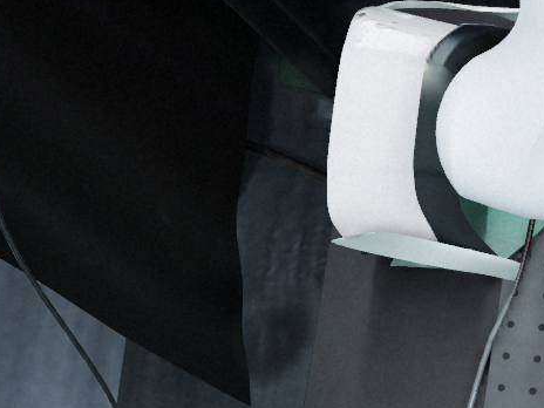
What distance separates the point at [503, 192] from the camera?
A. 341 cm
B. 157 cm
B.
Of the point at [219, 116] and the point at [85, 259], which lies nearer to the camera?
A. the point at [85, 259]
B. the point at [219, 116]
A.
How do the point at [467, 86] and the point at [277, 346] compare, which is closer to the camera?
A. the point at [467, 86]
B. the point at [277, 346]
A.
Straight-line distance, the point at [277, 346] to the point at [155, 224]?
A. 63 cm
B. 128 cm
C. 31 cm
D. 259 cm
C.
What's the distance to the point at [155, 224] from the camera position?
A. 128 cm
B. 269 cm
B.
how far away is the point at [121, 36] from the camera in this shot
A. 122 cm
B. 57 cm
C. 26 cm
D. 263 cm
D.
How far does the point at [121, 36] sit from the point at [219, 116]?
A. 48 cm
B. 31 cm
B.
